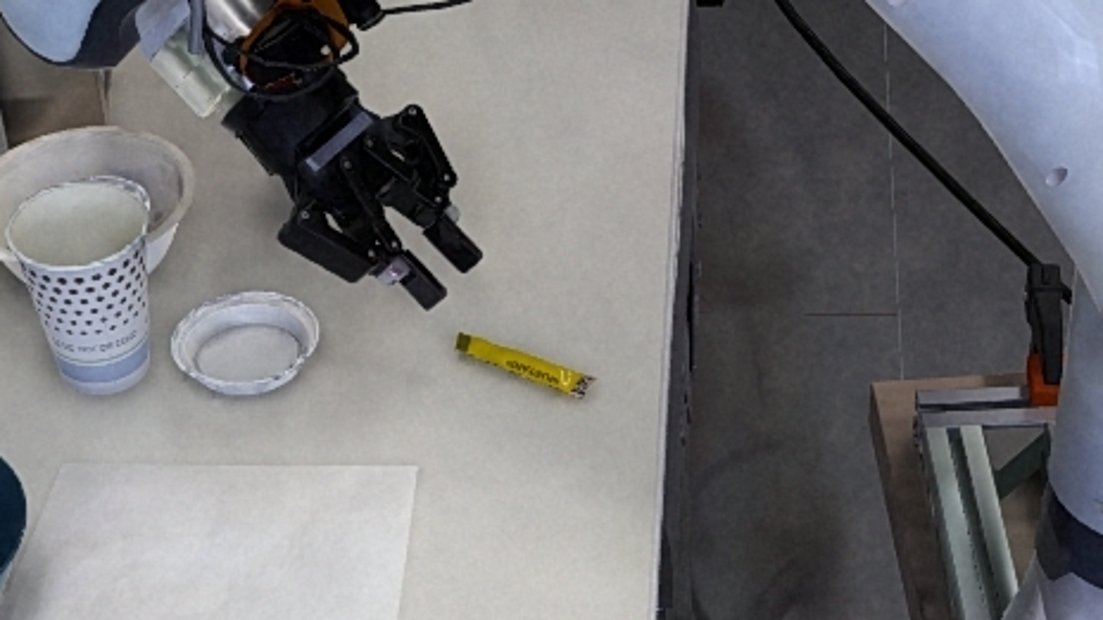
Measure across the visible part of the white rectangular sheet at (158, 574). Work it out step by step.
Real span: about 22.9 cm
Edge pixels: (16, 573), (403, 576)
Span in the image = sqrt((403 - 16)^2 + (576 - 573)^2) = 387 px
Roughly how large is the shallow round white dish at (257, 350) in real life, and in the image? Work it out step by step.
Real span: about 9.5 cm
Edge pixels: (171, 343), (317, 343)
Span in the image = 317 - 171 = 146 px
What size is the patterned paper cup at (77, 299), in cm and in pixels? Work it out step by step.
Real span: about 13.3 cm
Edge pixels: (77, 180), (77, 391)
Span in the image = 391 - 180 = 211 px
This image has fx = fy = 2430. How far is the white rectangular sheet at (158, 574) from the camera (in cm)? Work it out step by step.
Distance = focal length * real span / span in the image = 2430 * 22.9 / 387 = 143.8 cm
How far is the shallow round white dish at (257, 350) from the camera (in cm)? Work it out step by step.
Distance = focal length * real span / span in the image = 2430 * 9.5 / 146 = 158.1 cm
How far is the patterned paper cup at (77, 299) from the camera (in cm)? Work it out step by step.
Distance = focal length * real span / span in the image = 2430 * 13.3 / 211 = 153.2 cm
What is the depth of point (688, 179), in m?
1.749
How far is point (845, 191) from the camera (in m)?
3.040
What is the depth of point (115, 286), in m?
1.481
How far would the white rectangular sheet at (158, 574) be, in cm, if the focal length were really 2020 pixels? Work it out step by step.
Distance = focal length * real span / span in the image = 2020 * 22.9 / 387 = 119.5 cm
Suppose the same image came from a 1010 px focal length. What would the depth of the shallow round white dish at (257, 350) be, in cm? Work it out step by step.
Distance = focal length * real span / span in the image = 1010 * 9.5 / 146 = 65.7 cm
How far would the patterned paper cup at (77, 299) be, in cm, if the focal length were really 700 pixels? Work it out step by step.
Distance = focal length * real span / span in the image = 700 * 13.3 / 211 = 44.1 cm
